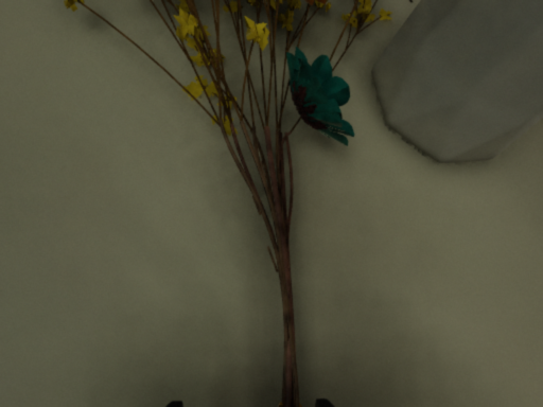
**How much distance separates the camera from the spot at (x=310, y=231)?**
16.1 cm

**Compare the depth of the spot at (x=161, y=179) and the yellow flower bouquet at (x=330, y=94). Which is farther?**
the spot at (x=161, y=179)

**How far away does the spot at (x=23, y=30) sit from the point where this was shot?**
16.2 cm

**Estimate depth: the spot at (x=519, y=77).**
14.2 cm

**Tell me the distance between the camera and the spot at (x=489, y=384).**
15.6 cm

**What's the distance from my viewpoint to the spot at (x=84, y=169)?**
14.8 cm

